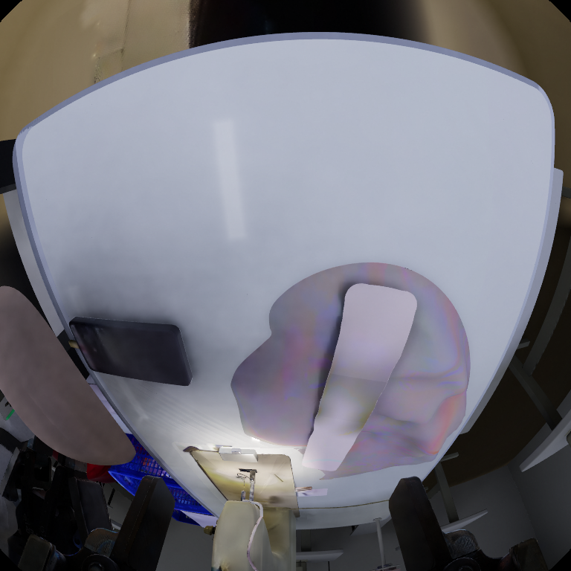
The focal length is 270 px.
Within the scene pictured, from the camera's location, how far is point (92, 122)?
15.6 cm

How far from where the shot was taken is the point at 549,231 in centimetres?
47.0

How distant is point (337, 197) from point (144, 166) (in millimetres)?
154

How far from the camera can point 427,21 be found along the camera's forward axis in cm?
54.2

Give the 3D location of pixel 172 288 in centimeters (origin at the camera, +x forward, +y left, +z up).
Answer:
(22.9, 10.2, -0.2)

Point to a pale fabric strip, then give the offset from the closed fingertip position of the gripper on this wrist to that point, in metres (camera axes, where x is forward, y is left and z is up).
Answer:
(351, 405), offset (0.157, -0.067, -0.047)

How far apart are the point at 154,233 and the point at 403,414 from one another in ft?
0.98

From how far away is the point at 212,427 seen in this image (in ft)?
1.08

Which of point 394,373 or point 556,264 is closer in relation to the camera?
point 394,373

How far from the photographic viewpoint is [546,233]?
47.3 cm

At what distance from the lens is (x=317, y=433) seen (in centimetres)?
29.1

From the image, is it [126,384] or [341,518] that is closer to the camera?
[126,384]

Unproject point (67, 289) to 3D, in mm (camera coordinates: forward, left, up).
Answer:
(232, 246, -5)

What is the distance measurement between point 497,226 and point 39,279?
39.68 inches

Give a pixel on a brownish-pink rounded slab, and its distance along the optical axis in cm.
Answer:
(58,397), 11.7 cm

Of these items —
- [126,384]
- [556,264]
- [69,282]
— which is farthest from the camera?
[556,264]

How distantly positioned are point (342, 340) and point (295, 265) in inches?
2.81

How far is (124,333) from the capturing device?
9.36 inches

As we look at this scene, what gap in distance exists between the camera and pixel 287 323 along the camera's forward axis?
0.767ft
